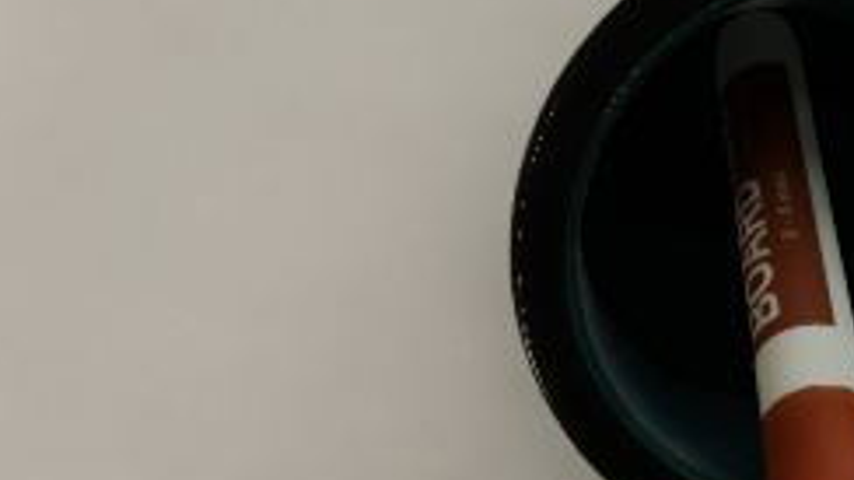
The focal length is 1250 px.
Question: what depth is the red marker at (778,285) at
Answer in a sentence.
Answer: The picture puts the red marker at (778,285) at a depth of 8.3 inches.

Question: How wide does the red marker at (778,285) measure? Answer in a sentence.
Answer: Measured across, the red marker at (778,285) comes to 0.7 inches.

